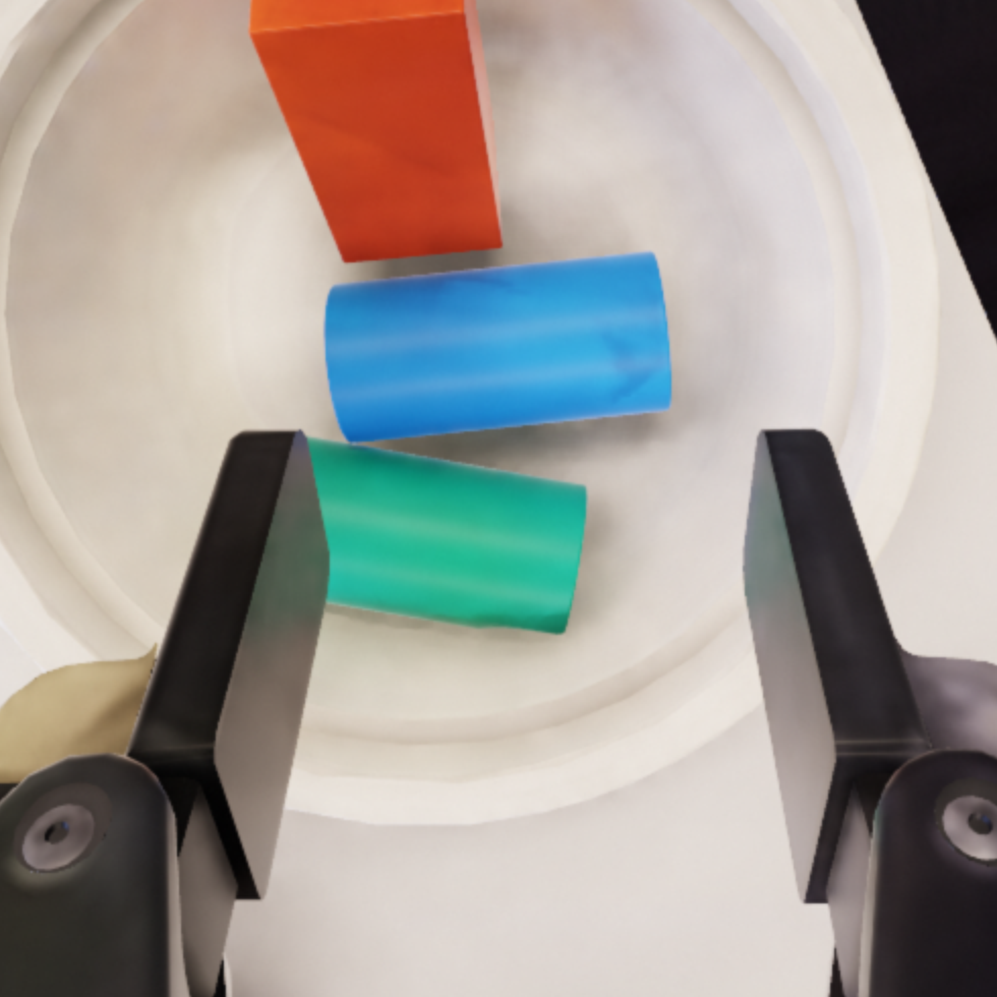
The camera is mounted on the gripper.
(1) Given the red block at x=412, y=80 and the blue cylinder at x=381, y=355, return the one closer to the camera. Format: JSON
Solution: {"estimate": "red block"}
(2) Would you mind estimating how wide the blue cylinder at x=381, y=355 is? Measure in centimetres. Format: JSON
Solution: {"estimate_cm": 2.8}
